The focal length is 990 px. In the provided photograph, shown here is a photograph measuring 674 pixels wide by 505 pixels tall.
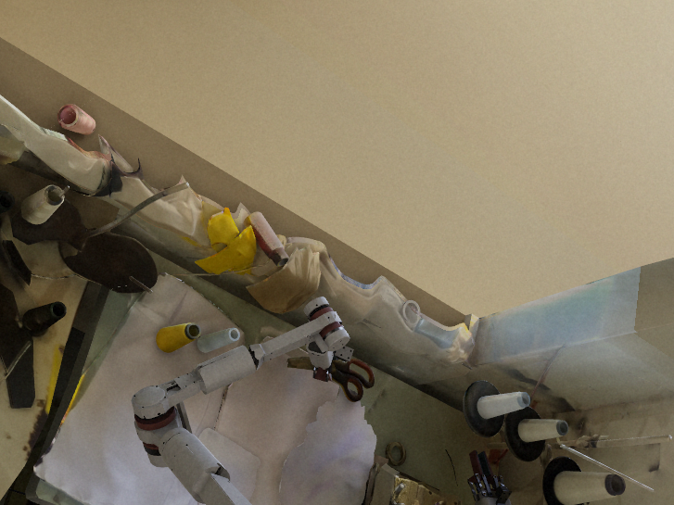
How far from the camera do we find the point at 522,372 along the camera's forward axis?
234.3cm

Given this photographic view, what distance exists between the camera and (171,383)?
1.690m

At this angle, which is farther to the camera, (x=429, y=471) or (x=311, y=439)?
(x=429, y=471)

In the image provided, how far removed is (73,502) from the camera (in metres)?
1.824

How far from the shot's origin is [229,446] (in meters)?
2.051

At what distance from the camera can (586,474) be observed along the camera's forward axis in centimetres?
217.7

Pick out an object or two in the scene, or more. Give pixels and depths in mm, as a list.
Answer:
- dark scrap (9,345): 1800 mm
- white thread cone (578,485): 2177 mm
- dark flat disc (127,267): 1952 mm
- beige cloth (287,290): 2102 mm

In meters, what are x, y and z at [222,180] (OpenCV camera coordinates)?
(-0.241, -0.151, 2.079)

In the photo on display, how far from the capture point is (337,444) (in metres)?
2.091

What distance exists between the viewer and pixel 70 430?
6.067 ft

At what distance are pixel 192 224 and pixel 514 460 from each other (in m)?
1.122

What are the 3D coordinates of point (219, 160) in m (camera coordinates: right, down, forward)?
(-0.463, -0.359, 3.899)

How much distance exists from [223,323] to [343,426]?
336 millimetres

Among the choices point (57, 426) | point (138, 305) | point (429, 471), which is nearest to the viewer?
point (57, 426)

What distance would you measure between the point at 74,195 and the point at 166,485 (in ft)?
1.982

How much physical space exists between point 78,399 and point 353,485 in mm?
612

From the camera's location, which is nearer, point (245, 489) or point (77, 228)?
point (77, 228)

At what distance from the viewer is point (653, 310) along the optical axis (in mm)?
2013
